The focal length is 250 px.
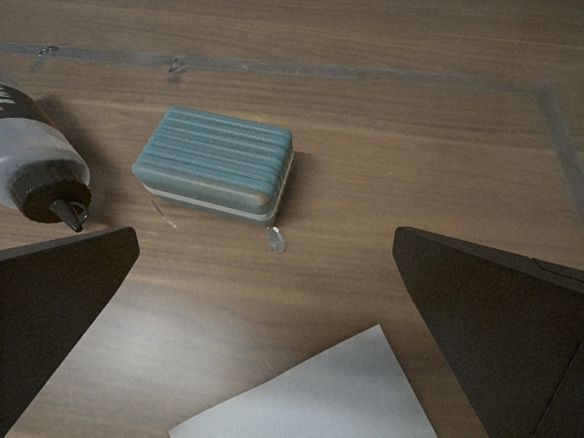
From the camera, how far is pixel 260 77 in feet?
0.945

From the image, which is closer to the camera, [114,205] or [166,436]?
[166,436]

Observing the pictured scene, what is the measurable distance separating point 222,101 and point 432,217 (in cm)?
24.4

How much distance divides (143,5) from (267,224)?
1.251ft

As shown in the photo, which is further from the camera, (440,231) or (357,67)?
(357,67)

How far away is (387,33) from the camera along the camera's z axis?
320 mm

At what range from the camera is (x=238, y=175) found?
0.178 m

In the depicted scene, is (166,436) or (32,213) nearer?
(166,436)

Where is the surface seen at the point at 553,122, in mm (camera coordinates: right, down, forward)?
(274, -101, 259)

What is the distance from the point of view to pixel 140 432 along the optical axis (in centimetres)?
15.9

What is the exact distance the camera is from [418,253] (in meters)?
0.067

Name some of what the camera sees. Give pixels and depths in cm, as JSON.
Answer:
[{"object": "small teal box", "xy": [239, 161], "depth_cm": 18.2}]

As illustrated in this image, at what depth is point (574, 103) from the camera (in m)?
0.270

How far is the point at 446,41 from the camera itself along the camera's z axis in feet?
1.026

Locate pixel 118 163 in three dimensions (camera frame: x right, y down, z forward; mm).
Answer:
(-169, -54, 241)

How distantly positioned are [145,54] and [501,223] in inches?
16.77

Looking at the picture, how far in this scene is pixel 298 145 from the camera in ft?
0.816

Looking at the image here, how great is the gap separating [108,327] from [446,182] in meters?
0.306
